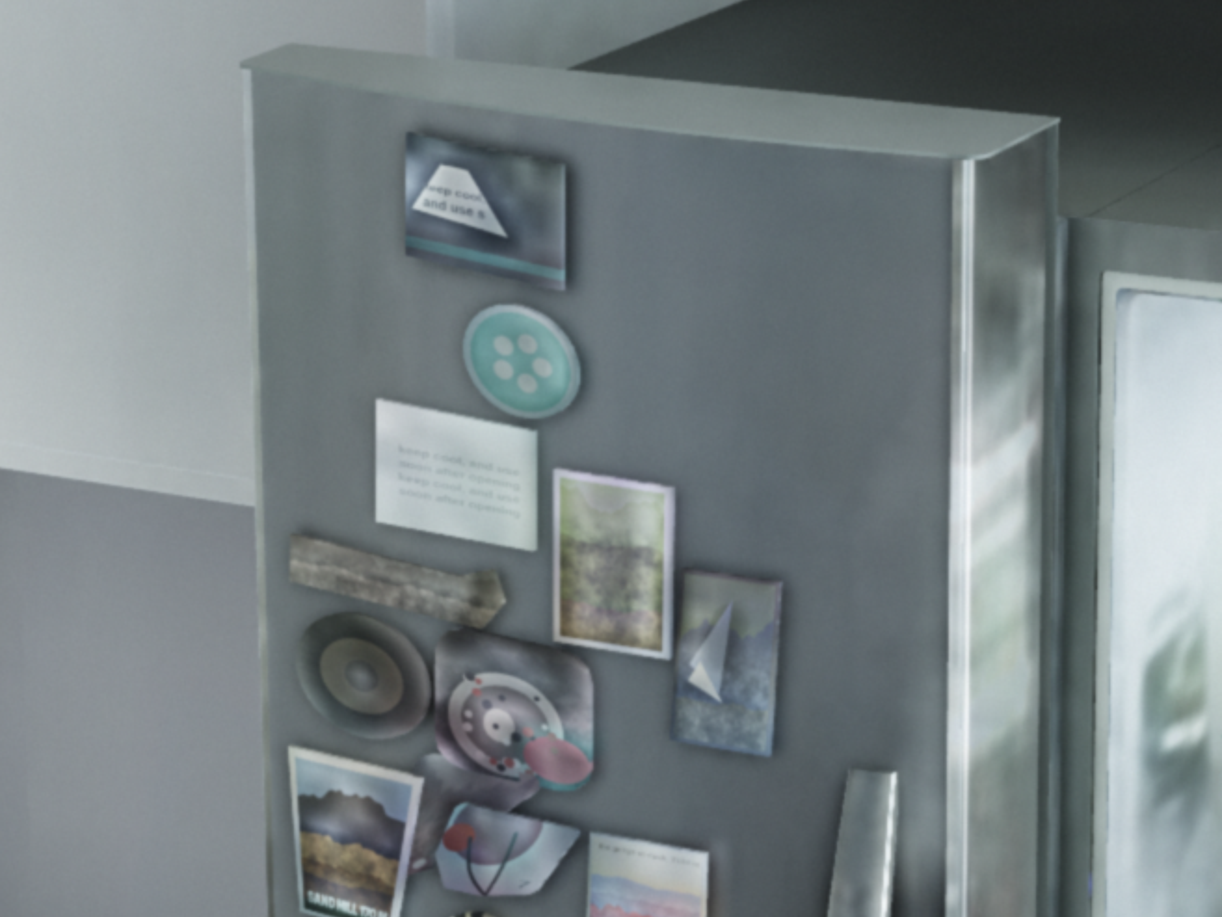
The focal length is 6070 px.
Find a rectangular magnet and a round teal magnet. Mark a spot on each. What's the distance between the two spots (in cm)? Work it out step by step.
Rectangular magnet: pixel (475, 201), depth: about 290.2 cm
Round teal magnet: pixel (508, 358), depth: about 291.5 cm
Difference in the image plane: about 7.6 cm
Depth difference = 291.5 - 290.2 = 1.3 cm
Total distance = sqrt(difference in the image plane^2 + depth difference^2) = sqrt(7.6^2 + 1.3^2) = 7.7 cm
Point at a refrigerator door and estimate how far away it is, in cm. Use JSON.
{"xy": [904, 434], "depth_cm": 283.3}
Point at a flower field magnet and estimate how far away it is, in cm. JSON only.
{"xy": [668, 916], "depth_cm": 294.9}
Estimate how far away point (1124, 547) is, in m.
2.934
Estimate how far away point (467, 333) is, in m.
2.925
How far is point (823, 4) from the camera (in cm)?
338.7
